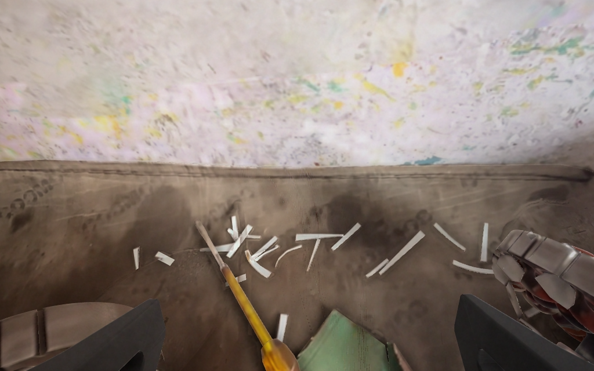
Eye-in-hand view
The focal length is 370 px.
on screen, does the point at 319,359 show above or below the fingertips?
below
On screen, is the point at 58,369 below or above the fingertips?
below
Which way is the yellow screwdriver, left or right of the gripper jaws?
left
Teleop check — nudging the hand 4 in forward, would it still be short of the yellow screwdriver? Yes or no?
no
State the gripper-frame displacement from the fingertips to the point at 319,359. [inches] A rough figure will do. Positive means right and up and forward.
(0, -4, 3)
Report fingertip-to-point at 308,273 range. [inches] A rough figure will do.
6
